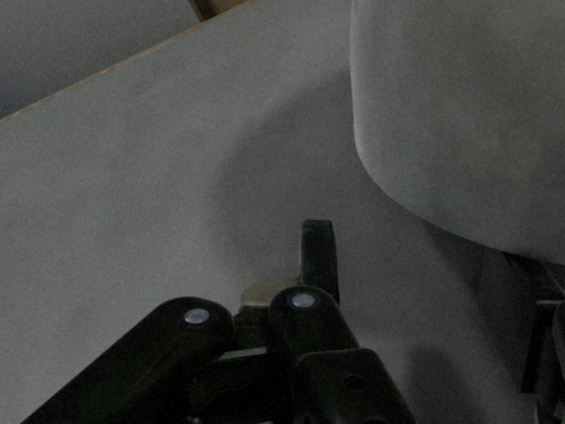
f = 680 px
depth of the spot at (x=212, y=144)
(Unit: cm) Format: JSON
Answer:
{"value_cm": 26.1}
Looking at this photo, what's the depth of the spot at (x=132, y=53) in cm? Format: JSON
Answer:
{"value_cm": 120.3}
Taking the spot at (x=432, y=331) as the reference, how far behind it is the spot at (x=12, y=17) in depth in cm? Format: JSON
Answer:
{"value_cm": 92.1}
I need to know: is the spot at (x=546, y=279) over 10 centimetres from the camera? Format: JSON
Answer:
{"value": true}
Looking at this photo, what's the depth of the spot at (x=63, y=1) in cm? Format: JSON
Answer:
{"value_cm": 111.1}
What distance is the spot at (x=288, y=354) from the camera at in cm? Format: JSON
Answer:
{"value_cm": 10.6}
